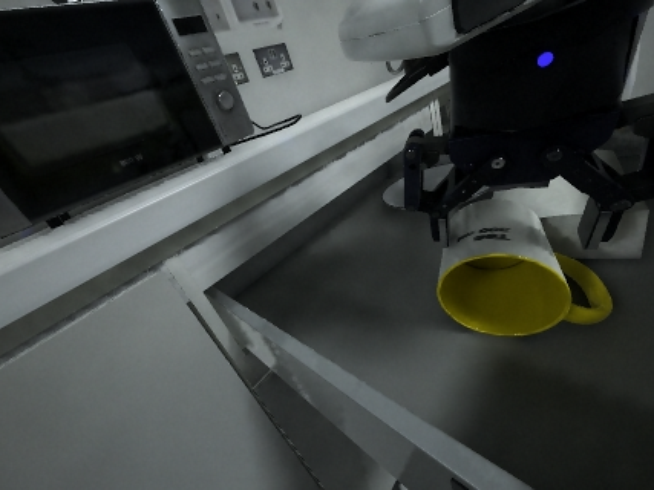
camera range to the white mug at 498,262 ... 0.285 m
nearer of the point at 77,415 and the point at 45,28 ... The point at 77,415
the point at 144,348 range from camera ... 0.221 m
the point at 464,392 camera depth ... 0.200 m
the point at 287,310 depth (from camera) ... 0.345 m
